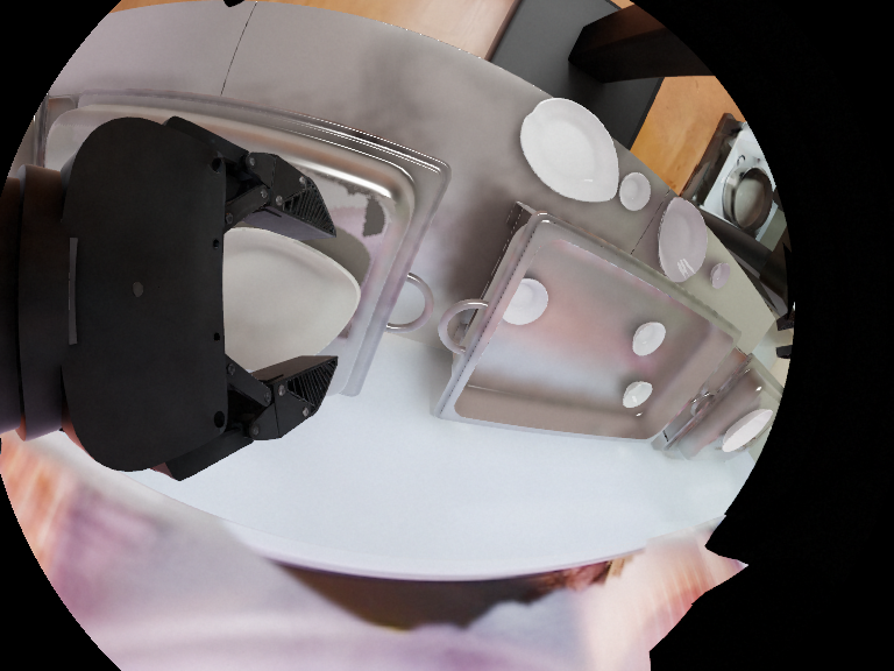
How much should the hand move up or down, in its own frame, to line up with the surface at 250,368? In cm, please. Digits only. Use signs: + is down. 6.0
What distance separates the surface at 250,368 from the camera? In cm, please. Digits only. 28.0
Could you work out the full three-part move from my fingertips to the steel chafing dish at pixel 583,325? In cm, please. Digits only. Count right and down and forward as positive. 27.5, 3.2, 30.9
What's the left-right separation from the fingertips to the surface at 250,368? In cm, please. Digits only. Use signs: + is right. -12.4
